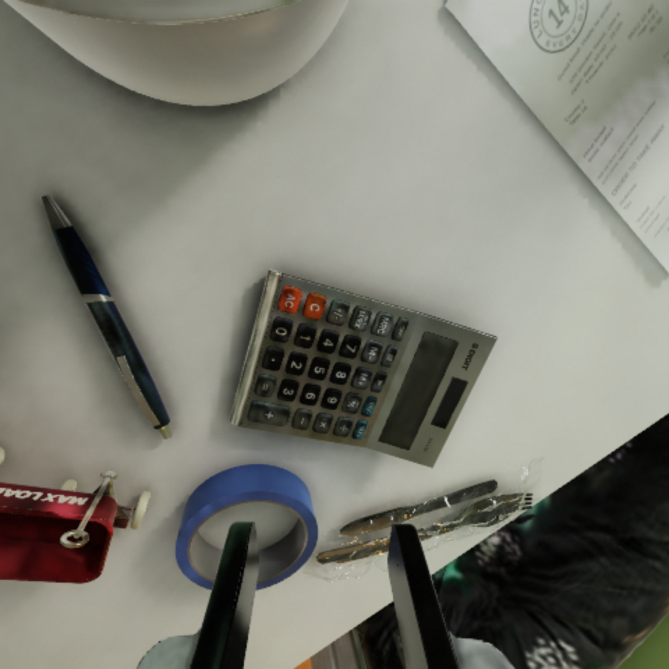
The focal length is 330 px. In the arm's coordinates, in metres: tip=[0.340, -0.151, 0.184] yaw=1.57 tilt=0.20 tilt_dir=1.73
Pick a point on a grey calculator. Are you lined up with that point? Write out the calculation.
Grey calculator: at (322, 392)
Spot straight below the gripper: (288, 380)
Offset right in the image ≈ 0.020 m
Offset up in the image ≈ -0.010 m
Image right, in the arm's axes = (cos(yaw), sin(yaw)) = (cos(1.57), sin(1.57)) = (0.001, 1.000)
Image up, in the arm's axes = (-sin(yaw), cos(yaw)) = (-1.000, 0.001)
Move = offset right × image right + offset up × image up = 0.020 × (0.001, 1.000) + (-0.010) × (-1.000, 0.001) = (0.010, 0.020) m
Goal = tip + move = (0.340, -0.151) + (0.010, 0.020) = (0.350, -0.131) m
Length of the move = √(0.010² + 0.020²) = 0.022 m
Lined up (within 0.02 m)? 0.022 ≥ 0.02, so no
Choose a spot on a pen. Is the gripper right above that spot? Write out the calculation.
Pen: at (77, 250)
Spot straight below the gripper: (288, 380)
Offset right in the image ≈ -0.097 m
Offset up in the image ≈ 0.078 m
Image right, in the arm's axes = (cos(yaw), sin(yaw)) = (cos(1.57), sin(1.57)) = (0.001, 1.000)
Image up, in the arm's axes = (-sin(yaw), cos(yaw)) = (-1.000, 0.001)
Move = offset right × image right + offset up × image up = -0.097 × (0.001, 1.000) + 0.078 × (-1.000, 0.001) = (-0.078, -0.097) m
Goal = tip + move = (0.340, -0.151) + (-0.078, -0.097) = (0.262, -0.248) m
Length of the move = √((-0.078)² + (-0.097)²) = 0.124 m
Lined up (within 0.02 m)? 0.124 ≥ 0.02, so no
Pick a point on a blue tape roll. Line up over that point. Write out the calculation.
Blue tape roll: at (280, 556)
Spot straight below the gripper: (288, 380)
Offset right in the image ≈ -0.011 m
Offset up in the image ≈ -0.149 m
Image right, in the arm's axes = (cos(yaw), sin(yaw)) = (cos(1.57), sin(1.57)) = (0.001, 1.000)
Image up, in the arm's axes = (-sin(yaw), cos(yaw)) = (-1.000, 0.001)
Move = offset right × image right + offset up × image up = -0.011 × (0.001, 1.000) + (-0.149) × (-1.000, 0.001) = (0.149, -0.011) m
Goal = tip + move = (0.340, -0.151) + (0.149, -0.011) = (0.489, -0.162) m
Length of the move = √(0.149² + (-0.011)²) = 0.149 m
Already lined up (within 0.02 m)? 0.149 ≥ 0.02, so no
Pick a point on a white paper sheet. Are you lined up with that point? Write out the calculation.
White paper sheet: at (647, 103)
Spot straight below the gripper: (288, 380)
Offset right in the image ≈ 0.215 m
Offset up in the image ≈ 0.152 m
Image right, in the arm's axes = (cos(yaw), sin(yaw)) = (cos(1.57), sin(1.57)) = (0.001, 1.000)
Image up, in the arm's axes = (-sin(yaw), cos(yaw)) = (-1.000, 0.001)
Move = offset right × image right + offset up × image up = 0.215 × (0.001, 1.000) + 0.152 × (-1.000, 0.001) = (-0.152, 0.215) m
Goal = tip + move = (0.340, -0.151) + (-0.152, 0.215) = (0.188, 0.064) m
Length of the move = √((-0.152)² + 0.215²) = 0.263 m
Lined up (within 0.02 m)? 0.263 ≥ 0.02, so no
